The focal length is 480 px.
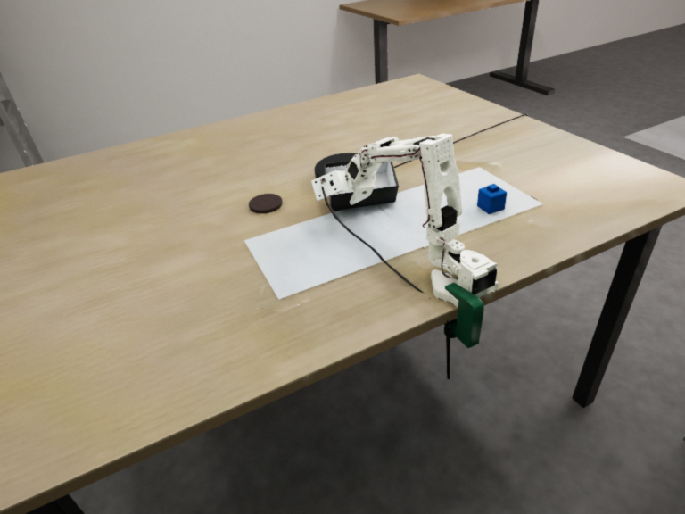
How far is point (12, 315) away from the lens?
0.851 meters

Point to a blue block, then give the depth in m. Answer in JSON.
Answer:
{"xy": [489, 199], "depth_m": 0.978}

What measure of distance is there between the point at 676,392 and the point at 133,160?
178.2 cm

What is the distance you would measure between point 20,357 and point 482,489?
113.8 centimetres

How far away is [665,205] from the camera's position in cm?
98.3

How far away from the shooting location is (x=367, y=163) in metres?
0.875

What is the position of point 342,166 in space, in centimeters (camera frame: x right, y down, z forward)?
(-0.1, -19.8, 104.9)

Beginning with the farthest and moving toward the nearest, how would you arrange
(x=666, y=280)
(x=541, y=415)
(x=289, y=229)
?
(x=666, y=280) → (x=541, y=415) → (x=289, y=229)

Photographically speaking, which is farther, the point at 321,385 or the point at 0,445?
the point at 321,385

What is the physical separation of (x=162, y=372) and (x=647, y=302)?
1.795m

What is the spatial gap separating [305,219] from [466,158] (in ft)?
1.530

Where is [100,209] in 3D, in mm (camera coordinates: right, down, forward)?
(-578, -114, 1142)

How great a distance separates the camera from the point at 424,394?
1549 millimetres

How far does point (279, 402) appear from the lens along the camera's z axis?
156.4 cm

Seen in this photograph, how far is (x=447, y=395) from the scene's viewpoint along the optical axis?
1540mm

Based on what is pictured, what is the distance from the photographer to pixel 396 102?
5.212 feet

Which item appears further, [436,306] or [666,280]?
[666,280]

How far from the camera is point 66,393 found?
0.701m
